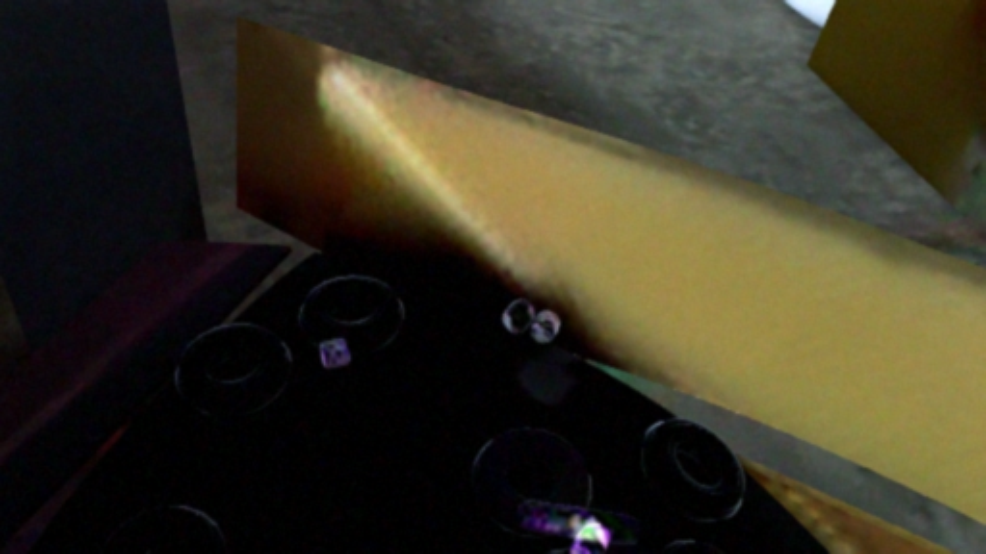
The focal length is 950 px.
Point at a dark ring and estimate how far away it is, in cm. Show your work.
Pixel: (316, 314)
Opposite edges: (304, 302), (400, 326)
Apparent span = sqrt((400 - 304)^2 + (326 - 302)^2) = 99 px
Real span: about 5.0 cm
Distance = focal length * real span / apparent span = 950 * 5.0 / 99 = 48.0 cm
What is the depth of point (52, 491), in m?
0.43
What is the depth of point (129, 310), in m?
0.55
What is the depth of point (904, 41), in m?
1.16
